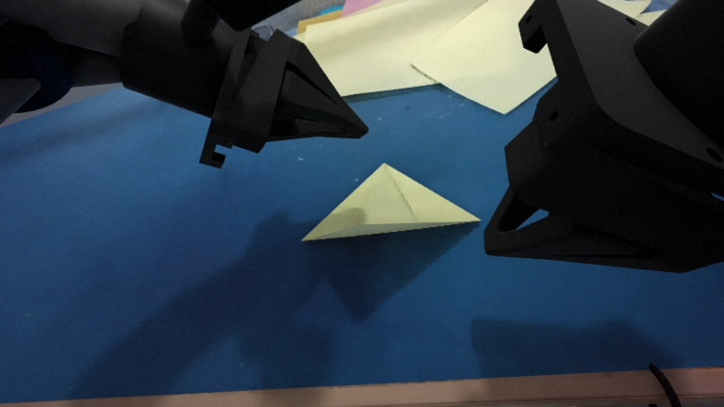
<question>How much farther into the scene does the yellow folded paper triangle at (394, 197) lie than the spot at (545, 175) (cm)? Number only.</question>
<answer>19.6</answer>
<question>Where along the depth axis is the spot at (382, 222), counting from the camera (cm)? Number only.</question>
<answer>26.0</answer>
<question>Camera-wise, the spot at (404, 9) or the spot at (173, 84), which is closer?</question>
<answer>spot at (173, 84)</answer>
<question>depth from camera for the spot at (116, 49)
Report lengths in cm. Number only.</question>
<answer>15.2</answer>
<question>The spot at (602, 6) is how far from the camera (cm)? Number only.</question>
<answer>9.6</answer>
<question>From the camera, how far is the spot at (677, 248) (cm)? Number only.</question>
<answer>8.8</answer>
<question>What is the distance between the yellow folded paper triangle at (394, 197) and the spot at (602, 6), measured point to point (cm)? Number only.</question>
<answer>18.8</answer>
